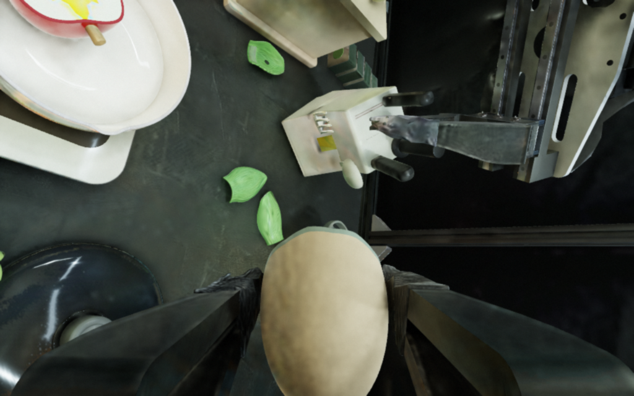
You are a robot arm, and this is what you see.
How far away does point (356,97) sit from the point where this was shot? (in millimetres)
That's 371 mm.
Am I right that the dark knife handle near (406,101) is closer to the camera than point (506,285), or not?
Yes
How far is the dark knife handle near (406,101) to point (13,39)? (in millimetres)
Approximately 277 mm.
In terms of distance from the camera, does point (198,18) exceed the green leaf near (276,62)?
No
What is the direct line distance between point (133,21) and the green leaf near (276,62)? (in millimetres)
About 197 mm.
Tell me the distance between the camera and point (133,21). (in millimetres)
Depth: 233 mm.
please estimate depth for point (485,211)
(in millimetres)
469 mm, roughly.
Give the depth of point (13,39) relative to the camera. (in millimetres)
Depth: 182 mm.
